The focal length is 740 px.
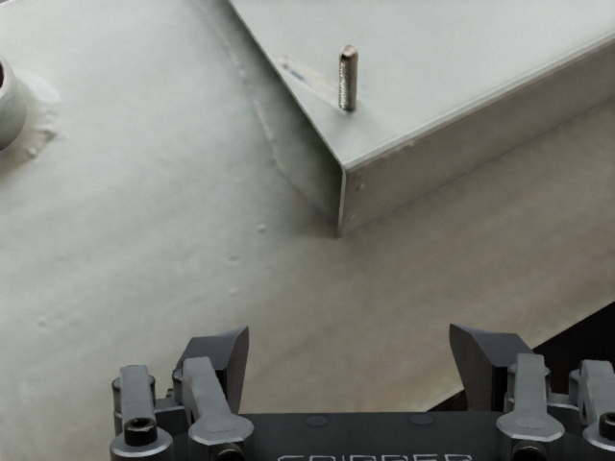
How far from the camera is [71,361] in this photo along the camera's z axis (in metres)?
0.257

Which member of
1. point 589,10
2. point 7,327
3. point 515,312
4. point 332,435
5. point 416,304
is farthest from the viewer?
point 515,312

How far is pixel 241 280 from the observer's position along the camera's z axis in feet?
0.895

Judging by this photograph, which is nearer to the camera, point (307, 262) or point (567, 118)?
point (307, 262)

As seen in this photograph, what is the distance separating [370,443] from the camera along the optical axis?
0.131 m

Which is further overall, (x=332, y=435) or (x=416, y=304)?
(x=416, y=304)

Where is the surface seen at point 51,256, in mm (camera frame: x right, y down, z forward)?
(-89, 9, 256)

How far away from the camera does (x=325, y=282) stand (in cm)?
28.4

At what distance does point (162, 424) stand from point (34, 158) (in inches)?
5.41

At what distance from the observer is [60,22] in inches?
11.77

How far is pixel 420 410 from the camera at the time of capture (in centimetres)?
36.3

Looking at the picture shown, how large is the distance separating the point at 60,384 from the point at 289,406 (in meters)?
0.090

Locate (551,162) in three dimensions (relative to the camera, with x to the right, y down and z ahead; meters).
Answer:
(0.102, -0.028, 0.309)

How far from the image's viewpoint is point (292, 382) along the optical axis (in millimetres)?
292

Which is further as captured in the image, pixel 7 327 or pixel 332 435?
pixel 7 327

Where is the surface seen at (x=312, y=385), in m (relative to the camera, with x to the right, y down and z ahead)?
(0.002, 0.062, 0.297)

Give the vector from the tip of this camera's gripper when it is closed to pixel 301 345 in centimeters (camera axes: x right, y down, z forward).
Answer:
(-1.5, 1.4, 5.0)

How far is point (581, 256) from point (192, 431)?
25.8 cm

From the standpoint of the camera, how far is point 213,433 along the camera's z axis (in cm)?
12.2

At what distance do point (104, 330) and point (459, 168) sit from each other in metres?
0.147

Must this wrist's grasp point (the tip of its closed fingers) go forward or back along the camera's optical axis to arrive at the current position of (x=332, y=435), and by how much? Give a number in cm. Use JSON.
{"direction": "back", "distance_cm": 10.2}

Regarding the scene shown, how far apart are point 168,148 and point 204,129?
15 millimetres

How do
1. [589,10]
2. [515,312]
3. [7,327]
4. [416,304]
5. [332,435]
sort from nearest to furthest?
1. [332,435]
2. [7,327]
3. [589,10]
4. [416,304]
5. [515,312]

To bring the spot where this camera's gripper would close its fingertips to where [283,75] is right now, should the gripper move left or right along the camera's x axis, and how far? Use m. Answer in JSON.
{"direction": "left", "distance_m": 0.021}

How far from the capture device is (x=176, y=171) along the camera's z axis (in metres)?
0.269

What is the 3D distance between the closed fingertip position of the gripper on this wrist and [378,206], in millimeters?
58

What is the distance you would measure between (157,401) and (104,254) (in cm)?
10.4
